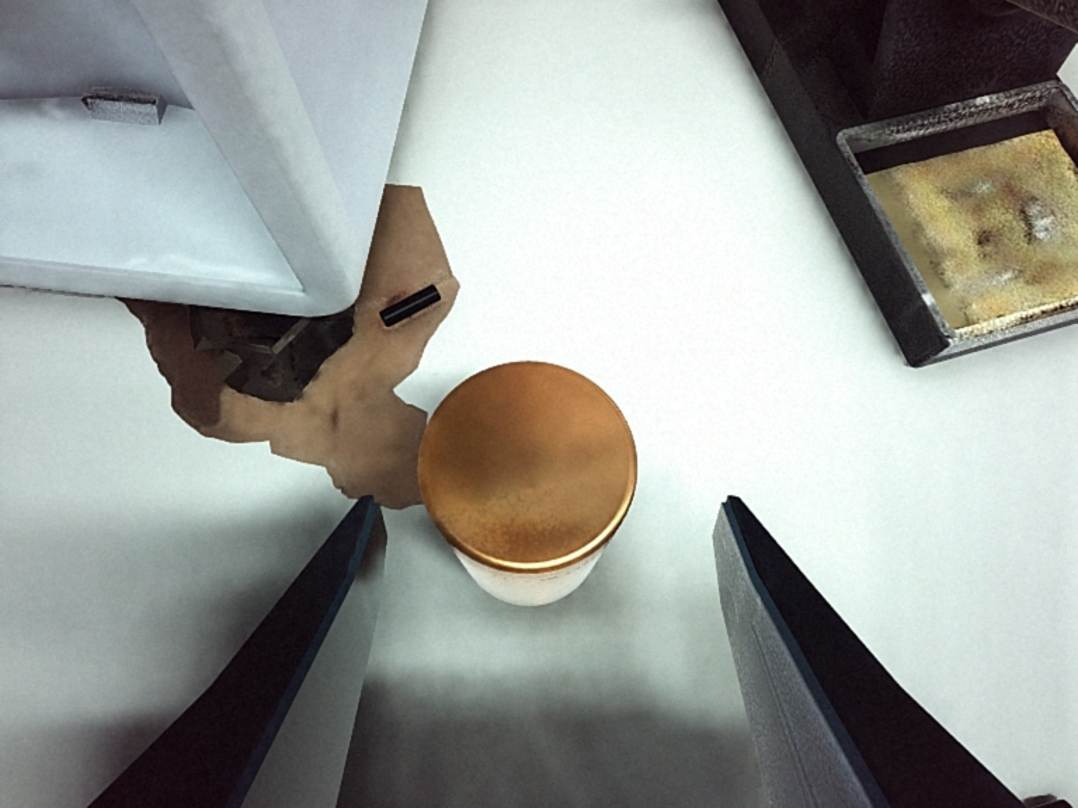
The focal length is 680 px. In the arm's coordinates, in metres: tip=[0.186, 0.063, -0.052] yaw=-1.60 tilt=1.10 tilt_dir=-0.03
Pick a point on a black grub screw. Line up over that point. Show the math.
Black grub screw: at (428, 299)
Spot straight below the gripper: (546, 543)
Gap right in the picture ≈ -0.031 m
Gap up in the picture ≈ 0.063 m
Picture right, in the arm's axes = (cos(yaw), sin(yaw)) = (cos(-1.60), sin(-1.60)) = (-0.029, -1.000)
Picture up, in the arm's axes = (-sin(yaw), cos(yaw)) = (1.000, -0.029)
Move = gap right × picture right + gap up × picture up = -0.031 × (-0.029, -1.000) + 0.063 × (1.000, -0.029) = (0.064, 0.029) m
New position = tip + move = (0.186, 0.063) + (0.064, 0.029) = (0.250, 0.092) m
Length of the move = √(0.064² + 0.029²) = 0.070 m
Lined up before the move (within 0.02 m)? 0.070 ≥ 0.02, so no
